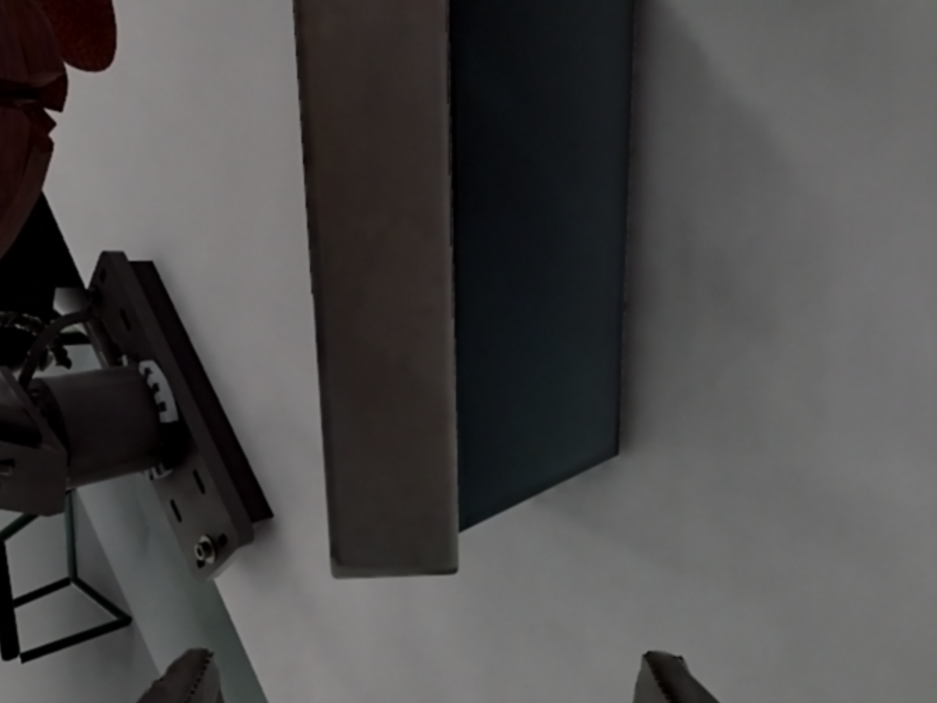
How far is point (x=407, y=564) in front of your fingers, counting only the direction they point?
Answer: It's 4.6 centimetres.
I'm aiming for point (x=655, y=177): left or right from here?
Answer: Hmm, right.
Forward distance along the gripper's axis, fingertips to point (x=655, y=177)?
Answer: That'd be 14.3 centimetres.
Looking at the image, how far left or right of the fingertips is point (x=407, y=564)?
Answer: Estimate: 0.3 centimetres left.
